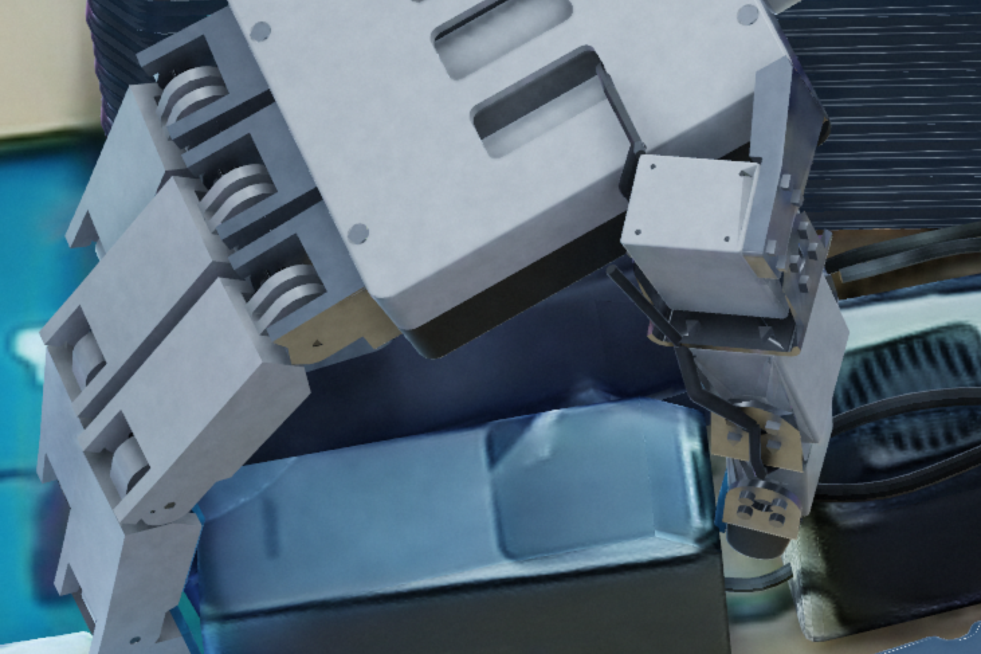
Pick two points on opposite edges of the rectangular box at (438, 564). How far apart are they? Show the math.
Actual size: about 13.2 cm
Endpoints: (198, 588), (720, 536)
Size in the image = sqrt((720 - 198)^2 + (588 - 536)^2) = 525 px
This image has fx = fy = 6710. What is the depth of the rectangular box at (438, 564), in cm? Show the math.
Distance from the camera = focal length * actual size / size in the image = 6710 * 13.2 / 525 = 168.7 cm
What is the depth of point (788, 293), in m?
1.56
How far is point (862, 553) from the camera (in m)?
1.70
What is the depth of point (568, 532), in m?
1.67
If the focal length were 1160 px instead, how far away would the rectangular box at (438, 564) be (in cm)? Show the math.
Distance from the camera = focal length * actual size / size in the image = 1160 * 13.2 / 525 = 29.2 cm
